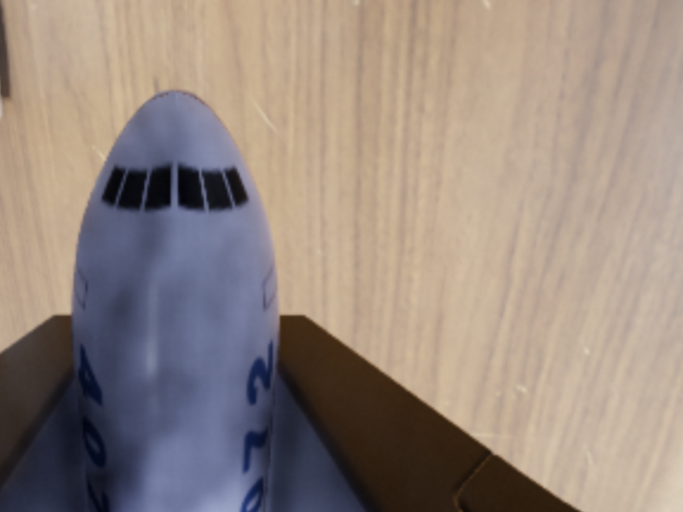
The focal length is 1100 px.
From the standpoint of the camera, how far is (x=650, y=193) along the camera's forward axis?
351 millimetres

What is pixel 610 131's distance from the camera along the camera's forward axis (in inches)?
13.59

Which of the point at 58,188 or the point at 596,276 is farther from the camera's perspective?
the point at 58,188

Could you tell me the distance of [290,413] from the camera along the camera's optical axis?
86 mm

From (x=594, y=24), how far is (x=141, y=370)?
274mm

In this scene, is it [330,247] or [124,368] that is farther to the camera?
[330,247]

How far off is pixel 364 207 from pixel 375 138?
0.031m

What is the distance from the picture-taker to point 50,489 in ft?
0.262

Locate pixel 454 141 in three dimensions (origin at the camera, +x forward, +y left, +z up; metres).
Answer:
(0.371, -0.036, 0.038)

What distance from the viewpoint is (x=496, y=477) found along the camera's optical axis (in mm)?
71

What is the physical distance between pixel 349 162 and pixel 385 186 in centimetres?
1.5

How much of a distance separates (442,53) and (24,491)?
0.977 ft

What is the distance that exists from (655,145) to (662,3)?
45mm

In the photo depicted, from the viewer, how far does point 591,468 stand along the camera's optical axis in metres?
0.428

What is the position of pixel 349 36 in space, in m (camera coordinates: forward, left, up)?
(0.365, -0.002, 0.072)

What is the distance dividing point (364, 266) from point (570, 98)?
110mm

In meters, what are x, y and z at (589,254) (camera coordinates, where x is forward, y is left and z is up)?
(0.374, -0.080, 0.000)

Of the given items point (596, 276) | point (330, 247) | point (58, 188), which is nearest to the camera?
point (596, 276)

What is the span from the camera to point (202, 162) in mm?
75

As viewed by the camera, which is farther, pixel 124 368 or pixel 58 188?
pixel 58 188

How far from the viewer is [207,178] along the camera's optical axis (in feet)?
0.246

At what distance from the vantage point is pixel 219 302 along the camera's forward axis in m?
0.078

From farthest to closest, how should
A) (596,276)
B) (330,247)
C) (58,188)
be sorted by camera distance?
(58,188) > (330,247) > (596,276)
